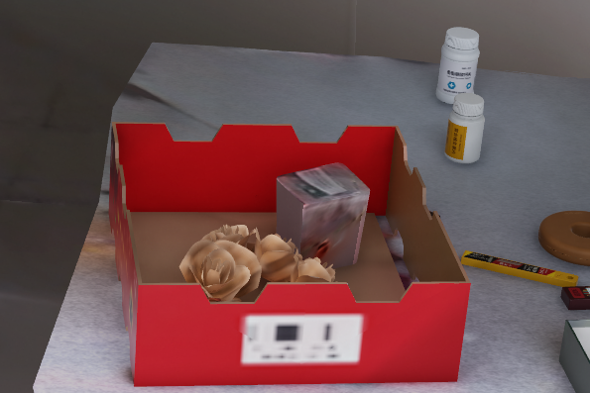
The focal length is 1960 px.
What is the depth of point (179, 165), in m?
1.755
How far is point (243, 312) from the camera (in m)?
1.502
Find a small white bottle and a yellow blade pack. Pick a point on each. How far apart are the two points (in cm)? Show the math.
Small white bottle: at (457, 135), depth ≈ 192.2 cm
Yellow blade pack: at (491, 264), depth ≈ 174.2 cm
Difference across the image ≈ 13.2 cm
Depth difference = 192.2 − 174.2 = 18.0 cm
Distance = √(difference across the image² + depth difference²) = √(13.2² + 18.0²) = 22.3 cm
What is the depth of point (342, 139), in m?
1.773
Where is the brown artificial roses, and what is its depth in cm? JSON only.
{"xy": [225, 268], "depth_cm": 161.4}
